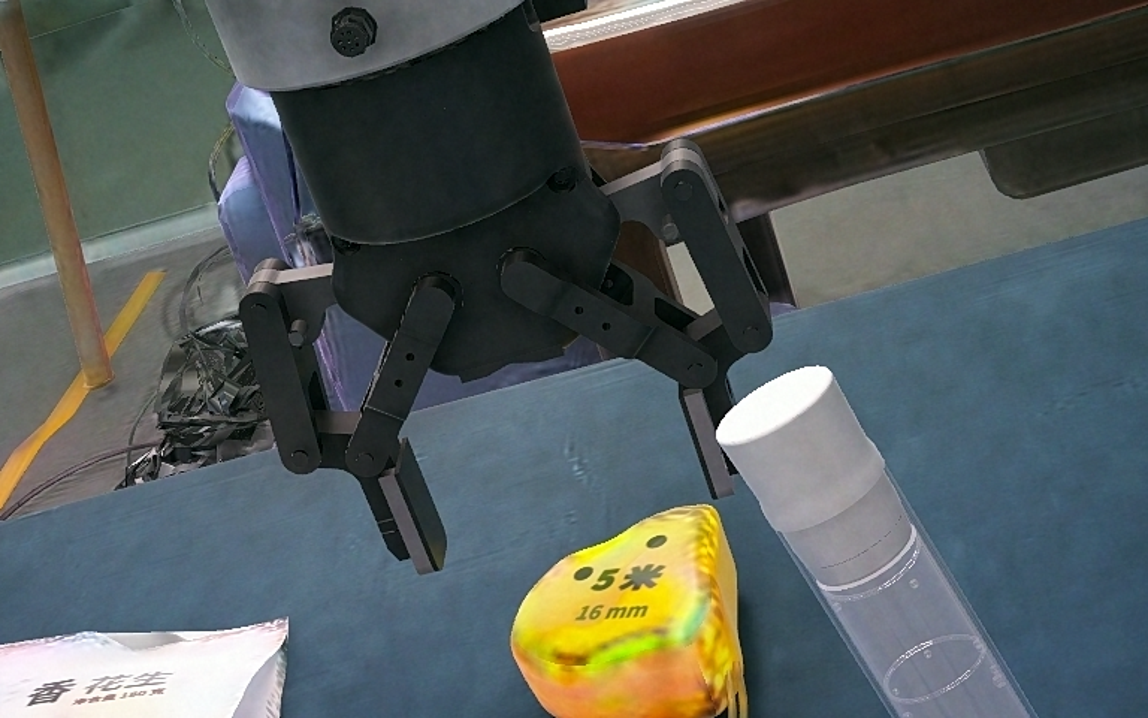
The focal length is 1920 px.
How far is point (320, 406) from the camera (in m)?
0.576
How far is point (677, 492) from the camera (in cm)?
71.0
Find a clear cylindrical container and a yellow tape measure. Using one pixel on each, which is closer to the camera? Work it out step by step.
Clear cylindrical container: at (878, 560), depth ≈ 29.6 cm
Yellow tape measure: at (639, 642), depth ≈ 56.9 cm
Comparison: 29.6 < 56.9
Closer: clear cylindrical container
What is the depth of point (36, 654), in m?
0.695
